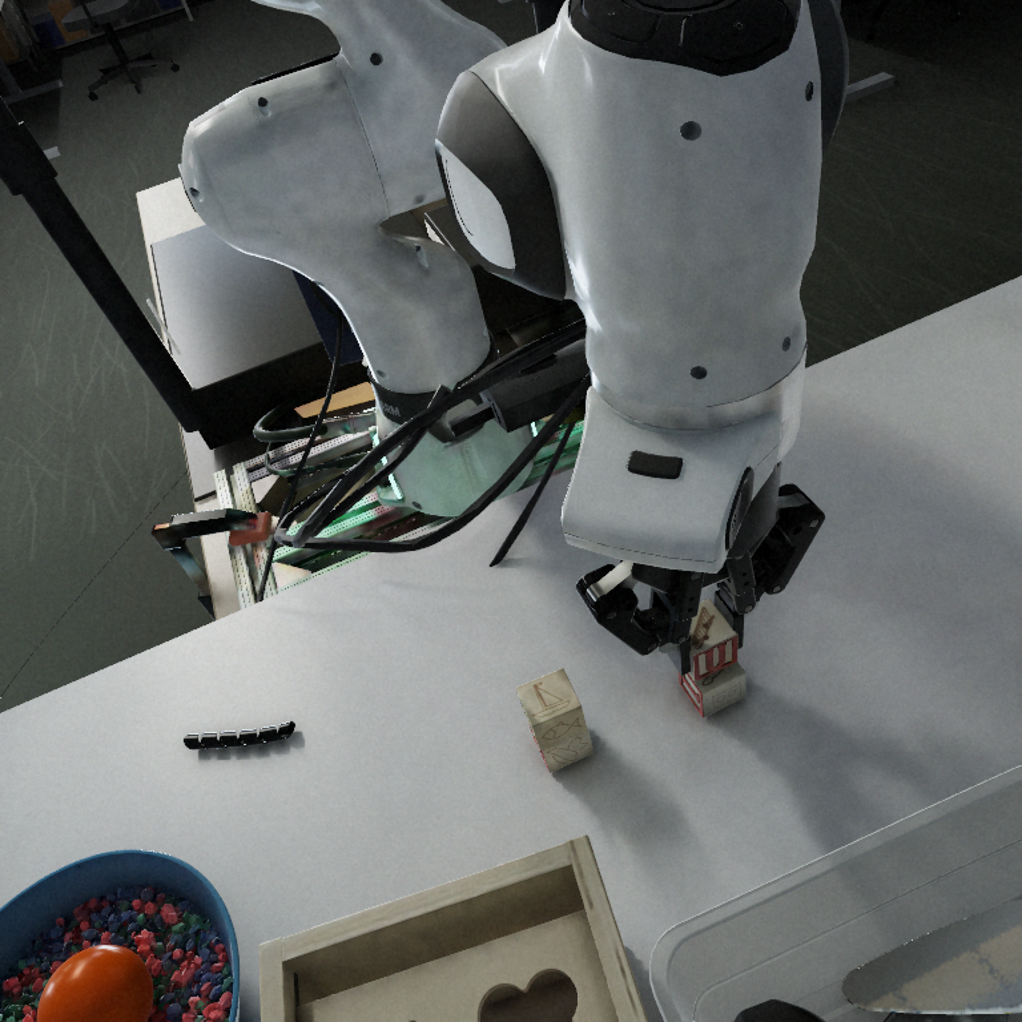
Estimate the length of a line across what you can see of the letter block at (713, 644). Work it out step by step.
True size ≈ 4.0 cm
Endpoints: (713, 605), (713, 673)
Size in pixels = 673 - 605 = 68 px
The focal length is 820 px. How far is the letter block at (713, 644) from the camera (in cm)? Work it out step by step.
Distance = focal length × true size / size in pixels = 820 × 4.0 / 68 = 48.2 cm
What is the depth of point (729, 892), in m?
0.444
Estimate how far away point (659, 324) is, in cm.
28.8
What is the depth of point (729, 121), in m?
0.238
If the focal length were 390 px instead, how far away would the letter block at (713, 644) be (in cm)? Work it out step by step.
Distance = focal length × true size / size in pixels = 390 × 4.0 / 68 = 22.9 cm
